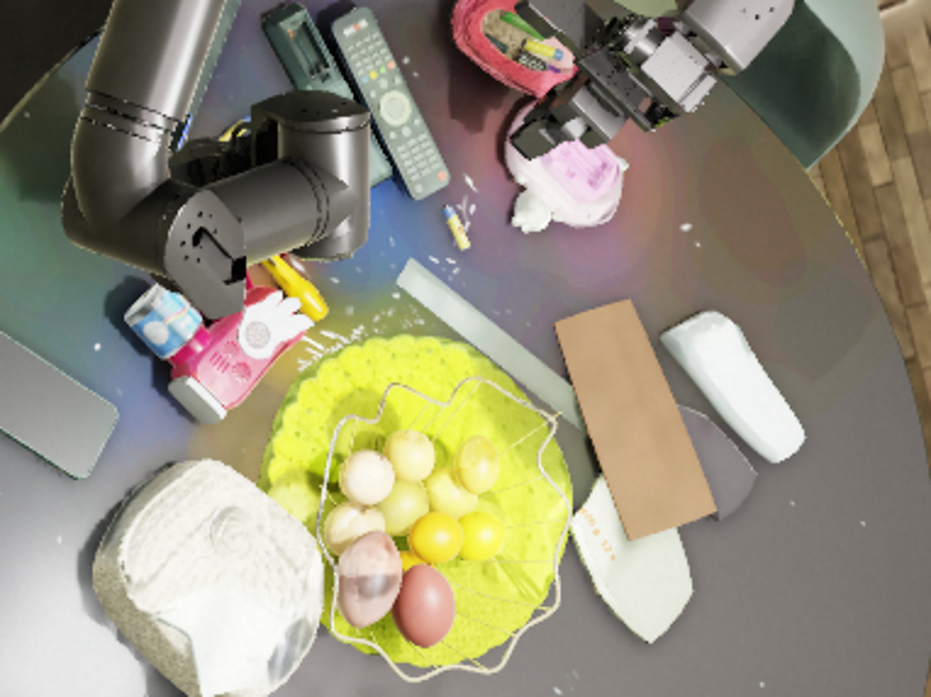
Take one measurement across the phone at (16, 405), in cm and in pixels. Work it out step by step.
Real size ≈ 7.9 cm
Endpoints: (0, 431), (46, 361)
Apparent size = √((46 - 0)² + (431 - 361)²) = 84 px
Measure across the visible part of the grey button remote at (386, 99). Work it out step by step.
Real size ≈ 18.8 cm
Endpoints: (345, 14), (432, 192)
Apparent size = √((432 - 345)² + (192 - 14)²) = 198 px
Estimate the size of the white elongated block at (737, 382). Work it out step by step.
Real size ≈ 16.8 cm
Endpoints: (687, 320), (794, 451)
Apparent size = √((794 - 687)² + (451 - 320)²) = 169 px
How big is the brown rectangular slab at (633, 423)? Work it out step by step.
Real size ≈ 22.3 cm
Endpoints: (591, 309), (673, 528)
Apparent size = √((673 - 591)² + (528 - 309)²) = 234 px
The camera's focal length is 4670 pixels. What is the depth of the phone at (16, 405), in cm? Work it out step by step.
Depth = focal length × real size / apparent size = 4670 × 7.9 / 84 = 439.2 cm
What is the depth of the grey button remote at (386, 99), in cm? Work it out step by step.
Depth = focal length × real size / apparent size = 4670 × 18.8 / 198 = 443.4 cm
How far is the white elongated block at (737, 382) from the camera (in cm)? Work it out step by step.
Depth = focal length × real size / apparent size = 4670 × 16.8 / 169 = 464.2 cm
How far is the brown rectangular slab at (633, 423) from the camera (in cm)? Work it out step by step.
Depth = focal length × real size / apparent size = 4670 × 22.3 / 234 = 445.0 cm
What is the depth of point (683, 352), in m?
4.513
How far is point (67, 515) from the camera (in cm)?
421.8
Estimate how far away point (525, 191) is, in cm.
448.4
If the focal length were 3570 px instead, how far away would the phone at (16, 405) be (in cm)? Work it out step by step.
Depth = focal length × real size / apparent size = 3570 × 7.9 / 84 = 335.8 cm
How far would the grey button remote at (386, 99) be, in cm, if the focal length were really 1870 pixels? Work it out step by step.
Depth = focal length × real size / apparent size = 1870 × 18.8 / 198 = 177.6 cm
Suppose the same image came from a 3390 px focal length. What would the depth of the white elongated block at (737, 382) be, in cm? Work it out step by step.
Depth = focal length × real size / apparent size = 3390 × 16.8 / 169 = 337.0 cm
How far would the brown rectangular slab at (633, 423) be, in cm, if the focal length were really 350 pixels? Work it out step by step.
Depth = focal length × real size / apparent size = 350 × 22.3 / 234 = 33.4 cm
